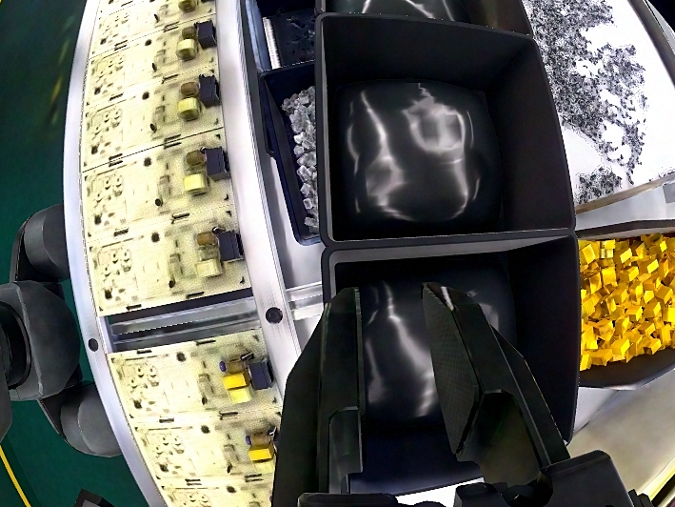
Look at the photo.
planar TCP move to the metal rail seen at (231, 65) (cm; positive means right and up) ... [-11.8, +8.3]
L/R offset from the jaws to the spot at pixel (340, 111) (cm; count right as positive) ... -1.9
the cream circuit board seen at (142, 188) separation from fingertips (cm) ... 24.0
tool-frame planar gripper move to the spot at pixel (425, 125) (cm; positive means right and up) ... [+2.8, +3.9]
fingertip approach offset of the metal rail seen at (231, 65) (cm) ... 21.0
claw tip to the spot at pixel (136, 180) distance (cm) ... 24.7
